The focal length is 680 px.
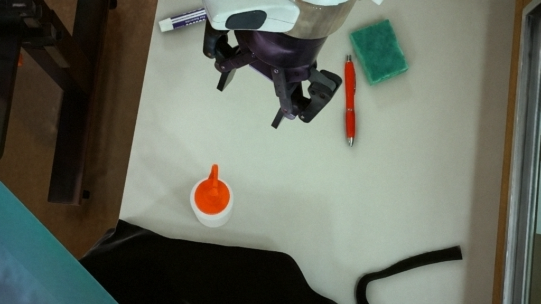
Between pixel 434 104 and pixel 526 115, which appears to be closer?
pixel 526 115

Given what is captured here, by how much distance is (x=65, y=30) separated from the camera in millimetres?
1366

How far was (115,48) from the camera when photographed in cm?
177.8

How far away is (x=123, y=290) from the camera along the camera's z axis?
2.869 feet

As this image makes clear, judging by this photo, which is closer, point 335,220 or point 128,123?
point 335,220

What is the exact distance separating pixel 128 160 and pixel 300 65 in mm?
1188

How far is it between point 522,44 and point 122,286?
24.36 inches

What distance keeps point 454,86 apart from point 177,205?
445 millimetres

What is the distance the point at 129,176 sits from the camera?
95.9cm

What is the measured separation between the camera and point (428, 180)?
38.86 inches

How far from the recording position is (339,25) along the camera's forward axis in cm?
56.5

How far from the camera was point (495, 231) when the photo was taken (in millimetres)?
981

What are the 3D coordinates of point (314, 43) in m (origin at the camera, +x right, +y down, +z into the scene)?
(0.037, -0.093, 0.583)

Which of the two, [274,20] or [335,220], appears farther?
[335,220]

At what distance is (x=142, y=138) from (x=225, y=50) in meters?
0.32

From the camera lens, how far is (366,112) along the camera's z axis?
3.275 ft

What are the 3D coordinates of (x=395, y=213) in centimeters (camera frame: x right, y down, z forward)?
(17.9, 8.8, 97.6)
